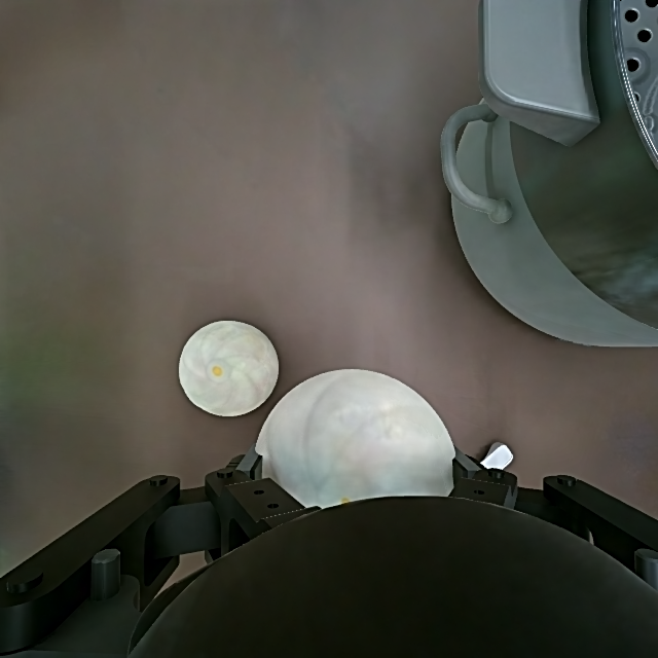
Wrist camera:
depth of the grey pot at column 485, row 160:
25.0 cm.
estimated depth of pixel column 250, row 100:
35.4 cm.
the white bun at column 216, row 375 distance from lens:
30.4 cm.
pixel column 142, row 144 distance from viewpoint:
35.6 cm.
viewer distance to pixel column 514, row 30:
15.1 cm.
